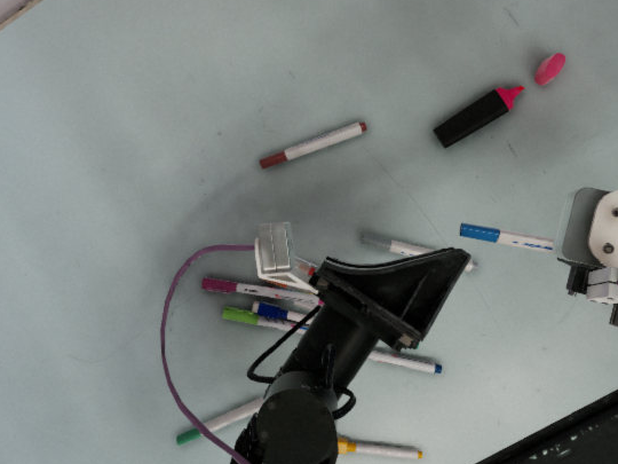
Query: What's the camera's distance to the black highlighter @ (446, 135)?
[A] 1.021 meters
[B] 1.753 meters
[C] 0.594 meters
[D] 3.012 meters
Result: C
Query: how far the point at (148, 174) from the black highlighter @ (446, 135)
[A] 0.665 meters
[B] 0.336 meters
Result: B
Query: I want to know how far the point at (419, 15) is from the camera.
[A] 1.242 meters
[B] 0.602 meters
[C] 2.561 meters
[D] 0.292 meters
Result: B
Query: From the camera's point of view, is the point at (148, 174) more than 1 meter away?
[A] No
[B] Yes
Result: A
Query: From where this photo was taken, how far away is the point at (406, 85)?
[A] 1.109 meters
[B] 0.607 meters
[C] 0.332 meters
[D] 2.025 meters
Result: B
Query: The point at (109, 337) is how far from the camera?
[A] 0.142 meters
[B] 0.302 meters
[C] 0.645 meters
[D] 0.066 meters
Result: C
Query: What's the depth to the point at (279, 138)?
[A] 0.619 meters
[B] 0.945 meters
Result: A
